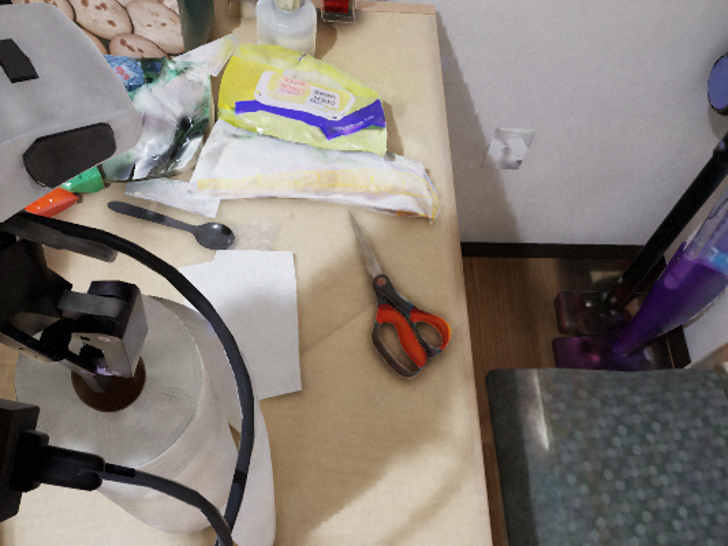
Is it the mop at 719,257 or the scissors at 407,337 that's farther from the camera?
mop
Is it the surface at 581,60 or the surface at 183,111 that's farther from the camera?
surface at 581,60
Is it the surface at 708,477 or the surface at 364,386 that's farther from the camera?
surface at 708,477
